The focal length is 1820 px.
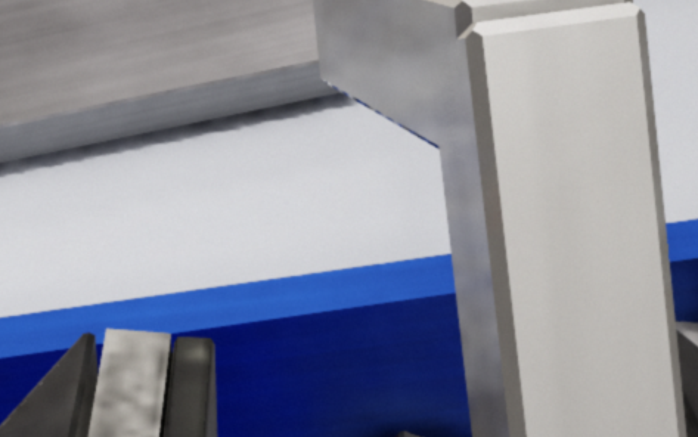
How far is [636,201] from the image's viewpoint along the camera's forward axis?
40mm

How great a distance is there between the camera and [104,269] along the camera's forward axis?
192mm

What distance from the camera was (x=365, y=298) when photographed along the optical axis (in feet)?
0.470

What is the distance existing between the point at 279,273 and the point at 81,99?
0.095ft

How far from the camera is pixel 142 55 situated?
201mm

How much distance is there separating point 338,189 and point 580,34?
16.1 cm

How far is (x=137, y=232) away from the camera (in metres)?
0.195

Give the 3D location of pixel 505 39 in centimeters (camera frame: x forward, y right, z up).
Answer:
(3.9, 0.3, 0.4)

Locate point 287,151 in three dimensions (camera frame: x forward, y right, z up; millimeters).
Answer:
(203, -7, 7)

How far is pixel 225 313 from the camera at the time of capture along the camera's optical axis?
0.142m

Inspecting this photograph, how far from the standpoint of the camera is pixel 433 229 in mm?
198

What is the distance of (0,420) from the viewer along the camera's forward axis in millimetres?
145

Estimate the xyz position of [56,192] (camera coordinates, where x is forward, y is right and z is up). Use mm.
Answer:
(198, -32, 3)

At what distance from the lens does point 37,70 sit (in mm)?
199
